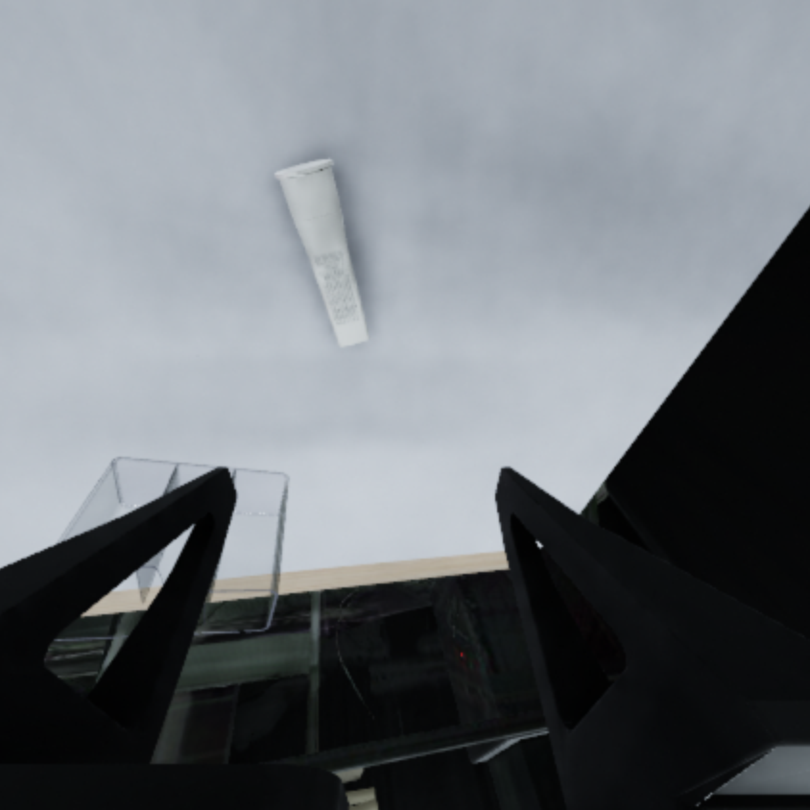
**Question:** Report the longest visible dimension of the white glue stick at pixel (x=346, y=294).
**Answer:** 60mm

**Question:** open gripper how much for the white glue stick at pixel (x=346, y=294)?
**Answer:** 20mm

